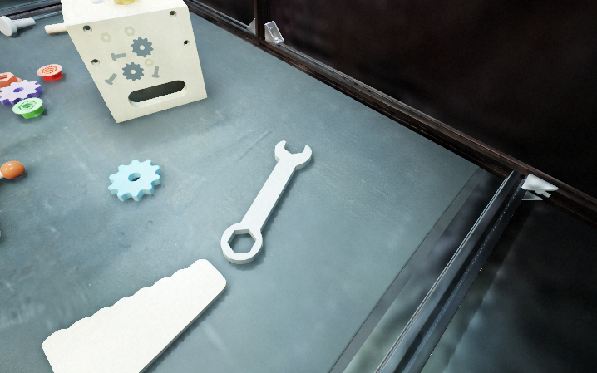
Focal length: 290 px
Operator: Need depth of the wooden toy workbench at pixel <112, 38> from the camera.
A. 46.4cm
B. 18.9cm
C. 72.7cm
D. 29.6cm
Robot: D
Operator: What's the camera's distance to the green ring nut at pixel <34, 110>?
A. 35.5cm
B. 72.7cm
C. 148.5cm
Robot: A
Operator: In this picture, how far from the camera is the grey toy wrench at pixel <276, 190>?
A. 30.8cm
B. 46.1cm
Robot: A
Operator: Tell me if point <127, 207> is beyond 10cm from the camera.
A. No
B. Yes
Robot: B
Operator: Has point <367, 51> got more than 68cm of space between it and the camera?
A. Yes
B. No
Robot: B
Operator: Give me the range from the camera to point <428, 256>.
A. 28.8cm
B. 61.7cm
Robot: A
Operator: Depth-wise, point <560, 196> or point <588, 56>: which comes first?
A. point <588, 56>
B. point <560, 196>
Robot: A
